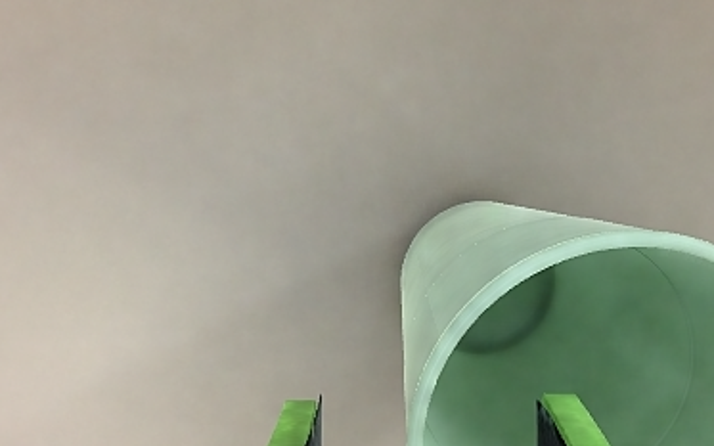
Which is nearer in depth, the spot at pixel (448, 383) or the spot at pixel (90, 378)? the spot at pixel (448, 383)
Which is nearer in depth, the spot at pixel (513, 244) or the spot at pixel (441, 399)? the spot at pixel (513, 244)
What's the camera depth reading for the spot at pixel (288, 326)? 30.0cm
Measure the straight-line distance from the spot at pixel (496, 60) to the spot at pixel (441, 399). 13.5cm
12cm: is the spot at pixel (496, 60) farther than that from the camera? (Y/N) Y
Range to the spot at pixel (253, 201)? 29.3cm
